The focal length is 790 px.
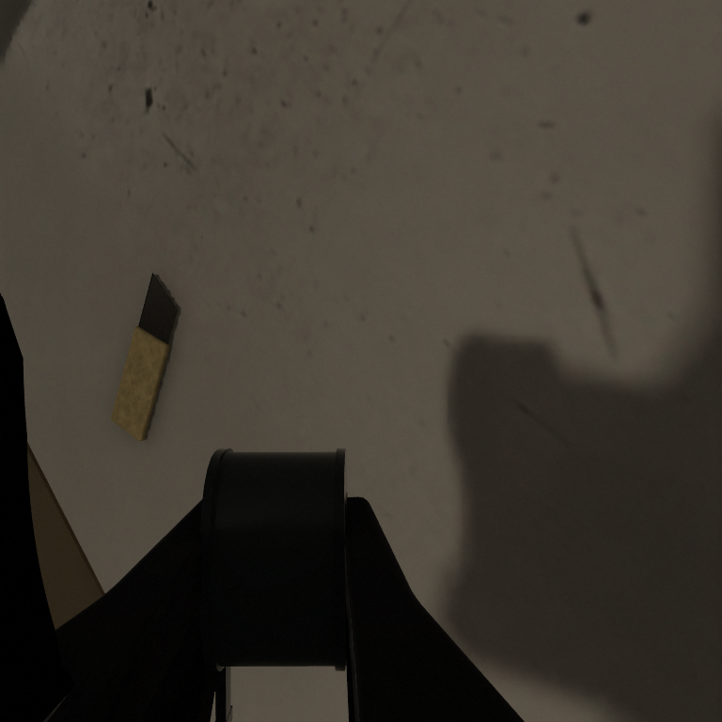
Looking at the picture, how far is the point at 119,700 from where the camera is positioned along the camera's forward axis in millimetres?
78

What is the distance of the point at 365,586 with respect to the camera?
94 mm

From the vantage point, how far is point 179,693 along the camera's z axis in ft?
0.362

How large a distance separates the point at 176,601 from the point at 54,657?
0.281ft

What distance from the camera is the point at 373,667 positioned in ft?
0.254

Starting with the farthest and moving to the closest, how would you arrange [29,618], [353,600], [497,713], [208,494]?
[208,494] > [353,600] > [497,713] > [29,618]

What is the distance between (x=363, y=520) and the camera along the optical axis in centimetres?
11.5

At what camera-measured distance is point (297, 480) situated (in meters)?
0.114

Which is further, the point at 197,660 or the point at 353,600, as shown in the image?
the point at 197,660

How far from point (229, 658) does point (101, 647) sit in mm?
36

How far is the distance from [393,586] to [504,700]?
24 mm

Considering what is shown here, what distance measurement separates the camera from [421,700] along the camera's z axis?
0.072m

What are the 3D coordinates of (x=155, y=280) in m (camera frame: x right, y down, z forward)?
(-0.076, -0.030, 0.293)

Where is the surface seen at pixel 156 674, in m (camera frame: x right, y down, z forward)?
(-0.023, 0.036, 0.089)

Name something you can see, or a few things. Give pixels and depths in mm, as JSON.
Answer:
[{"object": "coil", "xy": [256, 601], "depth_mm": 110}]

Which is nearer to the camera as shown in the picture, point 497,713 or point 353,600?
point 497,713

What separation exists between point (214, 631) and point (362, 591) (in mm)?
30

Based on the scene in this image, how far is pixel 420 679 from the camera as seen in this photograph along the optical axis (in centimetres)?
7.6
